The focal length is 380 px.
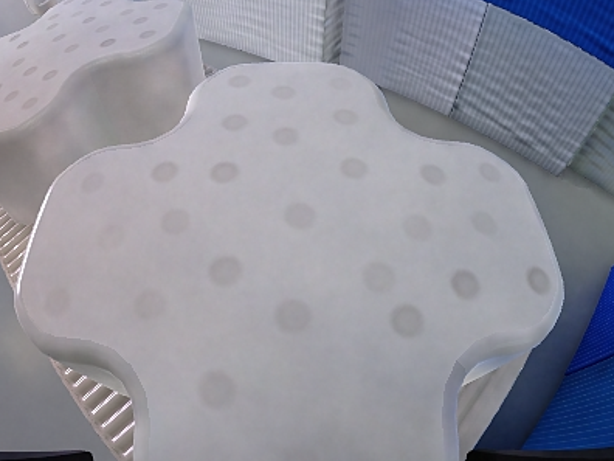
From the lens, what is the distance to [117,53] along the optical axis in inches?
4.60

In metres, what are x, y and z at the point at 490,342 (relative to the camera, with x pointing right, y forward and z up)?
(0.036, 0.066, -0.021)

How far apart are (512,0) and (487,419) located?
35.1cm

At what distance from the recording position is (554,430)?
0.20 m

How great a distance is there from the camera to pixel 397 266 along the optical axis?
0.07 meters

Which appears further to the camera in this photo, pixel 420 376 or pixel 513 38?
pixel 513 38

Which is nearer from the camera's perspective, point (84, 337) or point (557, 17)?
point (84, 337)

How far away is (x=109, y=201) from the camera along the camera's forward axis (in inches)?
3.13

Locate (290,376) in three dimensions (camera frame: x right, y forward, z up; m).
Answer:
(-0.003, 0.061, -0.025)

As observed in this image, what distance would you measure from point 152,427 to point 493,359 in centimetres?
6.7

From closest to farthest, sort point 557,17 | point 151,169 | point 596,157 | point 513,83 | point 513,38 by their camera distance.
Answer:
point 151,169
point 557,17
point 513,38
point 513,83
point 596,157

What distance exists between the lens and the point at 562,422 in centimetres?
20.2

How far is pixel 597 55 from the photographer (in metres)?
0.26

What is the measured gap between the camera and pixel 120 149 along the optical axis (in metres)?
0.09

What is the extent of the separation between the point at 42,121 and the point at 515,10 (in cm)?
37.8

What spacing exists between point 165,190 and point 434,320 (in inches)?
2.53

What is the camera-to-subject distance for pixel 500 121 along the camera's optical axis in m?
0.38

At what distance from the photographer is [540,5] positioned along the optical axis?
260mm

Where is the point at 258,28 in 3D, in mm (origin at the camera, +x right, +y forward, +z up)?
(-58, 429, 256)

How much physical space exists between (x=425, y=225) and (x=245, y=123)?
0.05 meters

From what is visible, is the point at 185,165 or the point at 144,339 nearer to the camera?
the point at 144,339

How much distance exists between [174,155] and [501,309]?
0.08 m

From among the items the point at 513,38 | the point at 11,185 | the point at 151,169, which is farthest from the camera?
the point at 513,38
